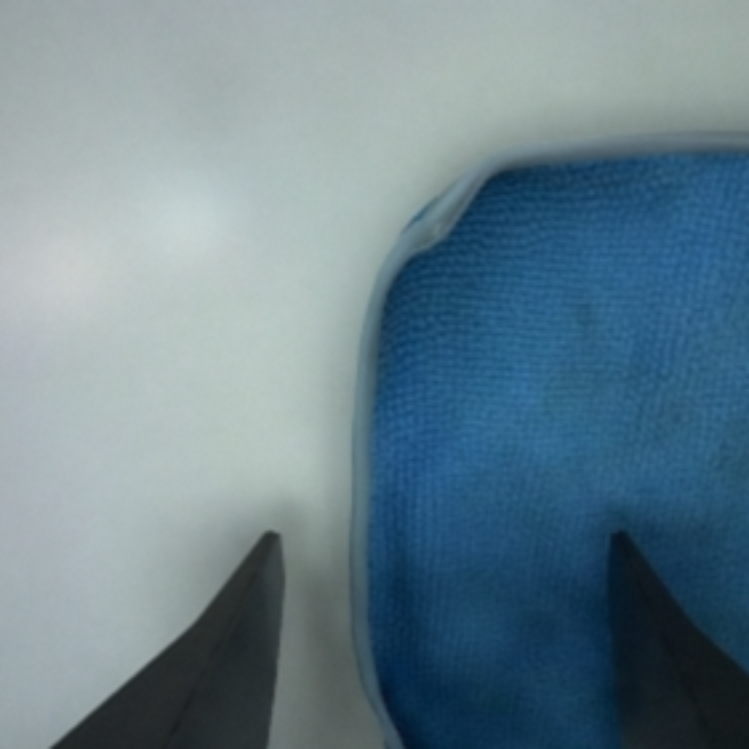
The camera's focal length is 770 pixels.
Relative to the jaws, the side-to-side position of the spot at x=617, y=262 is 31 millimeters right.
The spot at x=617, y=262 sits 141 millimeters from the camera.
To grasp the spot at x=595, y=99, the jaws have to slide right.
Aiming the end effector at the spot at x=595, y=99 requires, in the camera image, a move up.
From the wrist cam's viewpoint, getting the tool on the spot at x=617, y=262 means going up.
